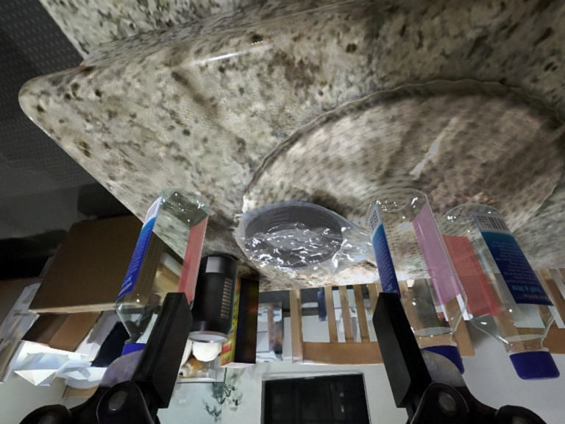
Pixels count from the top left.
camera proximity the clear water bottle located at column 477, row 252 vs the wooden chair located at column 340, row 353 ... the clear water bottle
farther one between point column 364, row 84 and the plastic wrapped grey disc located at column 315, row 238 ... the plastic wrapped grey disc located at column 315, row 238
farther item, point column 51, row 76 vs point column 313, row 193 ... point column 313, row 193
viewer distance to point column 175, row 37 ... 268 millimeters
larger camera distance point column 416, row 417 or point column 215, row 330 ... point column 215, row 330
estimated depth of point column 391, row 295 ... 120 millimeters
